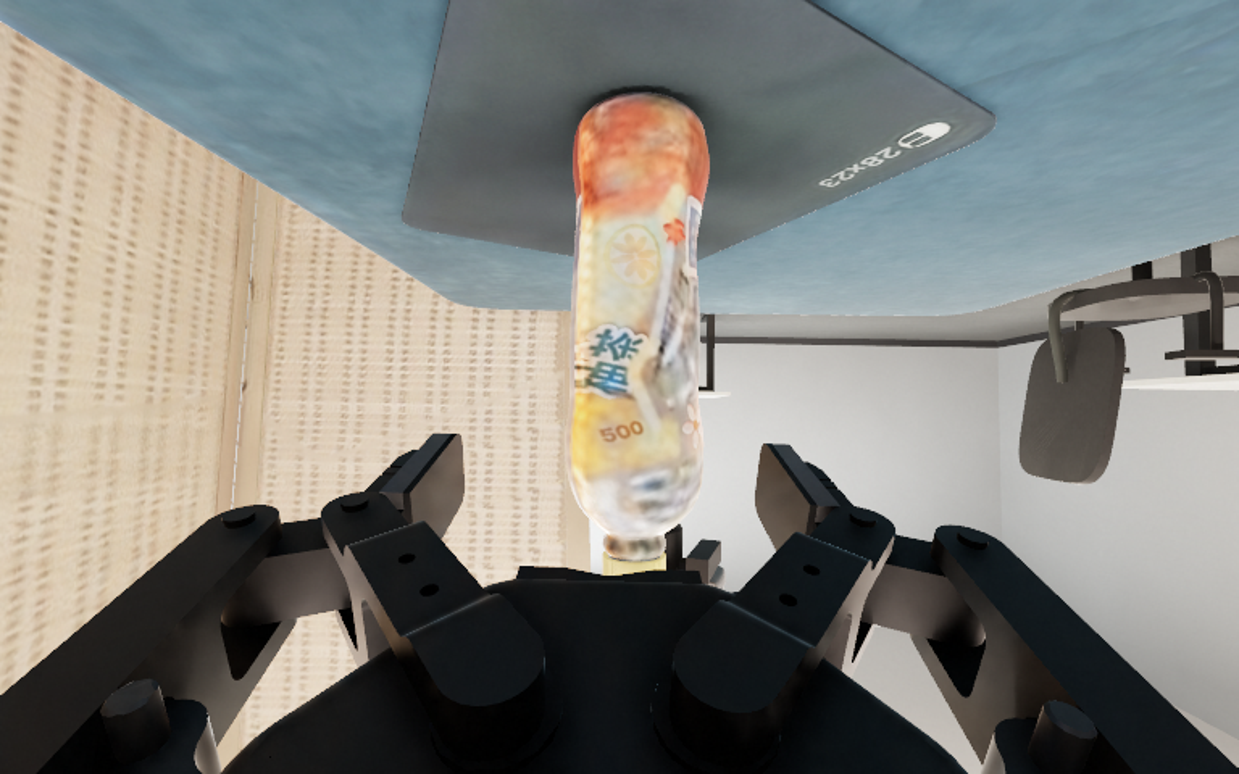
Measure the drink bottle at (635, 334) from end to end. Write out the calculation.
Actual size ≈ 20.1 cm
Edge pixels: (631, 562), (641, 92)
Apparent size = √((641 - 631)² + (562 - 92)²) = 470 px
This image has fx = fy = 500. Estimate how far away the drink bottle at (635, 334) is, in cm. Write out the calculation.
Distance from the camera = focal length · actual size / apparent size = 500 · 20.1 / 470 = 21.4 cm
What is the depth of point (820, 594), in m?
0.07
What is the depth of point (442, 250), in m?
0.45
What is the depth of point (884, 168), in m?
0.28
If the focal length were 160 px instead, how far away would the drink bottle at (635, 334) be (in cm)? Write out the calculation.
Distance from the camera = focal length · actual size / apparent size = 160 · 20.1 / 470 = 6.8 cm
